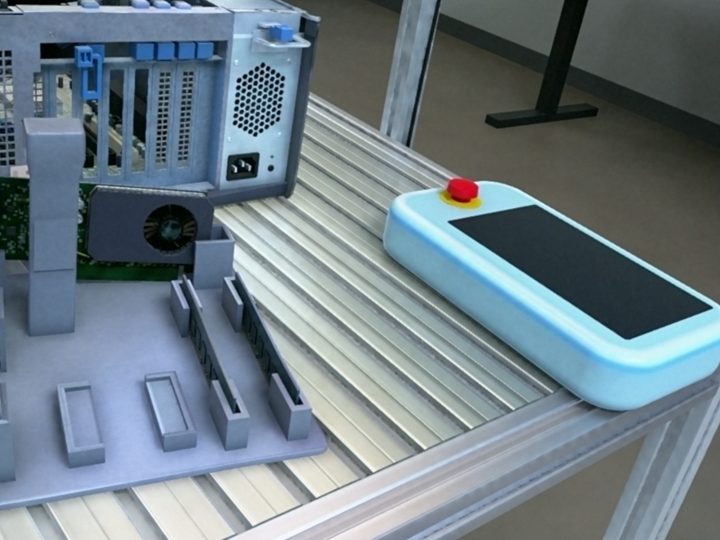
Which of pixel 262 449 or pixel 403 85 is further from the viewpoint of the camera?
pixel 403 85

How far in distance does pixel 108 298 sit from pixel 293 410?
7.21 inches

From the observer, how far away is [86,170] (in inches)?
28.13

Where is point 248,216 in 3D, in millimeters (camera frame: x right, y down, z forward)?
(-97, -47, 731)

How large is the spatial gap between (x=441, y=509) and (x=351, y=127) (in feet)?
1.980

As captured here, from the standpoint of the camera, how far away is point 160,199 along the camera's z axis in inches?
22.41

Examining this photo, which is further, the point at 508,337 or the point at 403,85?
the point at 403,85

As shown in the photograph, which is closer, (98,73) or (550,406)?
(550,406)

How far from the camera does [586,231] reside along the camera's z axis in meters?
0.702

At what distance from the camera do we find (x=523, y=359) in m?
0.600

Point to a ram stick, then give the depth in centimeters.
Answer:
(204,338), 51.1 centimeters

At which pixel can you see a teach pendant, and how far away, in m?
(550,297), 0.589 m

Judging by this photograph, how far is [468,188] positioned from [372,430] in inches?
10.76

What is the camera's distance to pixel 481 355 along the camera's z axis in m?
0.596

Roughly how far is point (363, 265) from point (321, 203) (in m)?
0.115

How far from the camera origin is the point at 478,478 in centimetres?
48.1

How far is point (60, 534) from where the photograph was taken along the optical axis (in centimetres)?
40.4

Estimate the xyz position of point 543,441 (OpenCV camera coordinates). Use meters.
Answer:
(0.115, 0.107, 0.521)

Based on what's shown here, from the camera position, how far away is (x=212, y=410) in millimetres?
480
